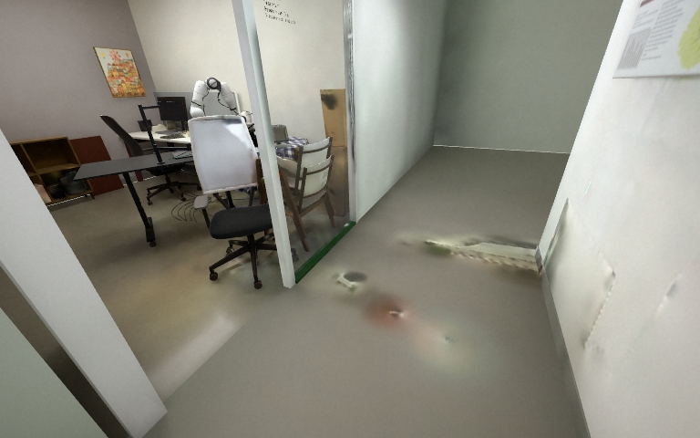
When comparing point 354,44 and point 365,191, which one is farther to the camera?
point 365,191

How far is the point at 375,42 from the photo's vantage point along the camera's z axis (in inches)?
98.40

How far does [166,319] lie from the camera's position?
5.590 feet

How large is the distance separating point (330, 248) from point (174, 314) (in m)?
1.226

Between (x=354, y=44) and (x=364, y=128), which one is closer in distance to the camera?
(x=354, y=44)

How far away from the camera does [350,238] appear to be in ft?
8.388

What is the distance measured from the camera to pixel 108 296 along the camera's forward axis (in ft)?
6.299

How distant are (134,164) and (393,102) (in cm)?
277.9

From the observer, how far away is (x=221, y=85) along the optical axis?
2.591 m

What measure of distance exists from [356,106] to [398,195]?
147.2 cm

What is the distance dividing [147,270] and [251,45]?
1.970 m

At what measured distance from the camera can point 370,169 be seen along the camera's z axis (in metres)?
2.941

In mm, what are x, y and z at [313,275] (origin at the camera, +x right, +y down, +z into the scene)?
(-283, 440, 2071)

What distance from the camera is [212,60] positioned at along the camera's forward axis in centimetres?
367.1

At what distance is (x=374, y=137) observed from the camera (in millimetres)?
2873

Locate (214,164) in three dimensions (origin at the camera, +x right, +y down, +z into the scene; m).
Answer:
(-1.071, -0.429, 2.086)

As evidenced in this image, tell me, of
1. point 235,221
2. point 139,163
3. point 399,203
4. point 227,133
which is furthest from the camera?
point 399,203
